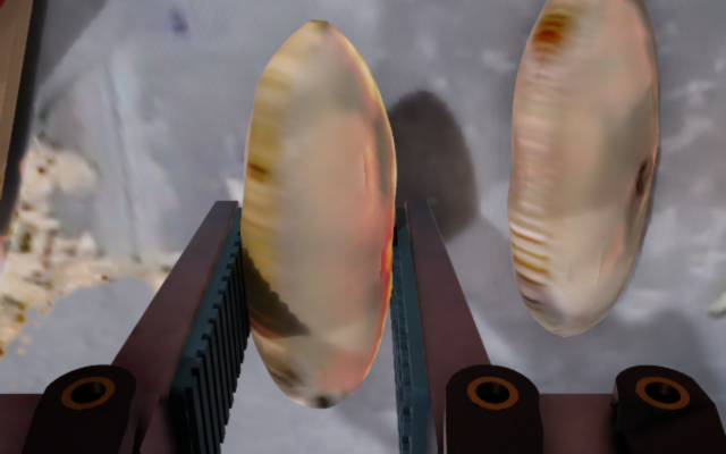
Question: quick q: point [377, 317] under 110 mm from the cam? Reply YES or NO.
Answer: NO

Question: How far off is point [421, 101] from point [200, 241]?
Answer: roughly 74 mm

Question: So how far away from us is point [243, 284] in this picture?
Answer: Approximately 139 mm.

